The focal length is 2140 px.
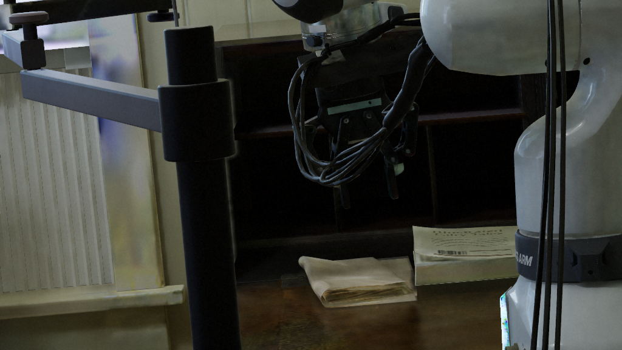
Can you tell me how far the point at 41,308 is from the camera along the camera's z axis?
291.0 centimetres

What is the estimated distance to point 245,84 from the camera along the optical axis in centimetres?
286.1

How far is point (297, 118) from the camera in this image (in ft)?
7.16

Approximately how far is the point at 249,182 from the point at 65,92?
3.906 feet

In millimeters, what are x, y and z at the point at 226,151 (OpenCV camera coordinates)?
(-55, -15, 1405)

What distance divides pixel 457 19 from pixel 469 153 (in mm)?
1071

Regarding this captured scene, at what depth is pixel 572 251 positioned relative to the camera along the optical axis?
1.81m

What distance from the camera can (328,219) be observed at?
2.74m

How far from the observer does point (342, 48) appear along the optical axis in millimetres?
2238

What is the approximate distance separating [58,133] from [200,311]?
157.9cm

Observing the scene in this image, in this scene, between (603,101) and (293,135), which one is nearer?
(603,101)

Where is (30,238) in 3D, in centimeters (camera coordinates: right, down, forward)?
(-39.2, 8.9, 299.0)

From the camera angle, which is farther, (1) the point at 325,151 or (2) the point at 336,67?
(1) the point at 325,151

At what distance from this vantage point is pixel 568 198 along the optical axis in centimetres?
182.5

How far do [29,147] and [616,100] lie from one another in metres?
1.33

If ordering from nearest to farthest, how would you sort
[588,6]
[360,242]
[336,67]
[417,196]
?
[588,6] → [336,67] → [360,242] → [417,196]

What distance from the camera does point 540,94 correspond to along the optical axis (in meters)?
2.61

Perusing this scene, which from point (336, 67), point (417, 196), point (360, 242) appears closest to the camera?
point (336, 67)

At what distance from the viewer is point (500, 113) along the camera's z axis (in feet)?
8.59

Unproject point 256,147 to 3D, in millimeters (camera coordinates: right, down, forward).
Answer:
(-73, -36, 2873)

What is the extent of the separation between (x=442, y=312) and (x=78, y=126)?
34.53 inches

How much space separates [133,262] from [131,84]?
0.24m

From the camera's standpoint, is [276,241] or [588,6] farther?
[276,241]
